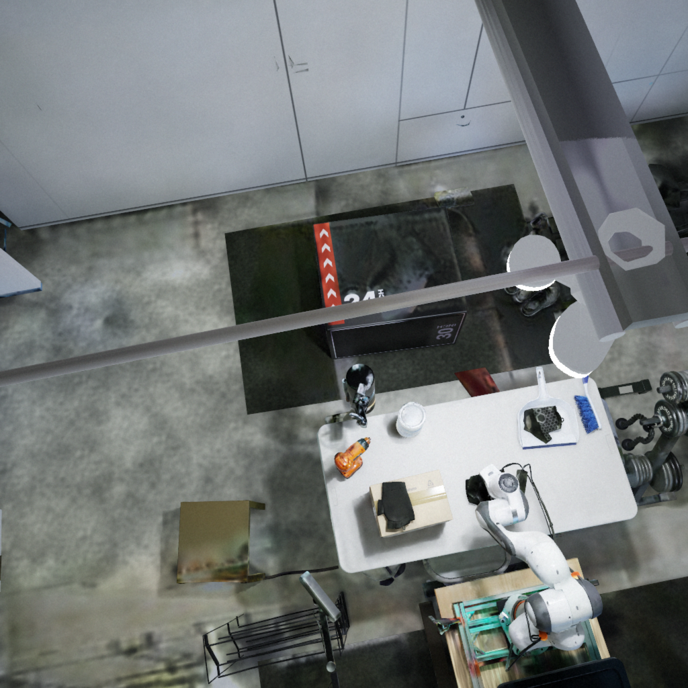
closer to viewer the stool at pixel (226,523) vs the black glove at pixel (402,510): the black glove
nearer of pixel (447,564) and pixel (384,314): pixel (447,564)
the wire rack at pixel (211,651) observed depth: 2.39 meters
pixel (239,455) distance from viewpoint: 3.36 meters
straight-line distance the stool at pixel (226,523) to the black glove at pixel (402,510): 1.19 meters
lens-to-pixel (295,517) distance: 3.24 meters
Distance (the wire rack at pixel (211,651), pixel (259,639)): 0.72 meters
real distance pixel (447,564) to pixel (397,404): 1.06 meters
